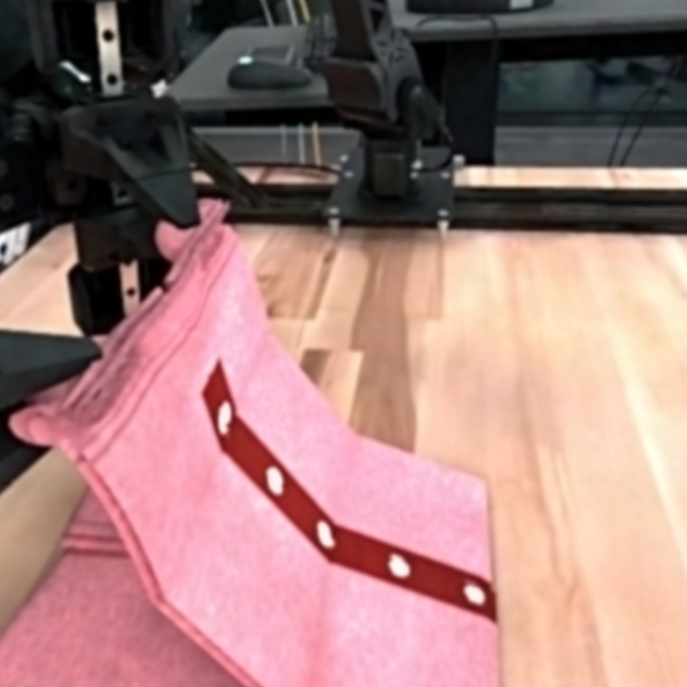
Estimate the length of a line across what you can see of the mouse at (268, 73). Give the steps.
Actual size ≈ 11.6 cm
Edge pixels: (227, 73), (310, 73)
Size in the image = 310 - 227 = 83 px
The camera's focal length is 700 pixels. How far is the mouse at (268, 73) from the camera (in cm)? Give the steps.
Distance = focal length · actual size / size in the image = 700 · 11.6 / 83 = 97.8 cm
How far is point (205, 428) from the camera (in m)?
0.271
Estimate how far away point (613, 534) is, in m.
0.360
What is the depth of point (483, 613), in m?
0.305
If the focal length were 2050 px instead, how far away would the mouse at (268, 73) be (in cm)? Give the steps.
Distance = focal length · actual size / size in the image = 2050 · 11.6 / 83 = 286.5 cm
